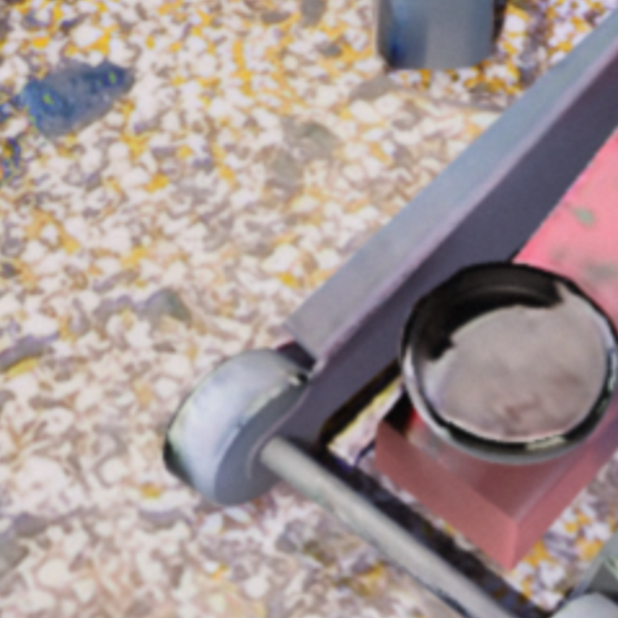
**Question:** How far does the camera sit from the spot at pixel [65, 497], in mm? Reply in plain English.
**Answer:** About 1218 millimeters.

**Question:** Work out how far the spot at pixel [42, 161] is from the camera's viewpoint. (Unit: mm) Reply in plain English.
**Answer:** Looks like 1346 millimeters.

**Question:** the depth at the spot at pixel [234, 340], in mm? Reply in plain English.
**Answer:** Estimated at 1271 millimeters.

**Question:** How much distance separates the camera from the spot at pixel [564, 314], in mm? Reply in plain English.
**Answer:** Looks like 1146 millimeters.

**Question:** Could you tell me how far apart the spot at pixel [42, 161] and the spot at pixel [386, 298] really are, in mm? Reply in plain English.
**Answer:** They're about 265 millimeters apart.

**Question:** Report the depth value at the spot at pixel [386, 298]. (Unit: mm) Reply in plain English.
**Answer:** It's about 1178 millimeters away.

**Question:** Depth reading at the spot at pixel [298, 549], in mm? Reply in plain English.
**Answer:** Approximately 1197 millimeters.

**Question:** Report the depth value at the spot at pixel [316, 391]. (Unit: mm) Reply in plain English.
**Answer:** The depth is 1179 millimeters.

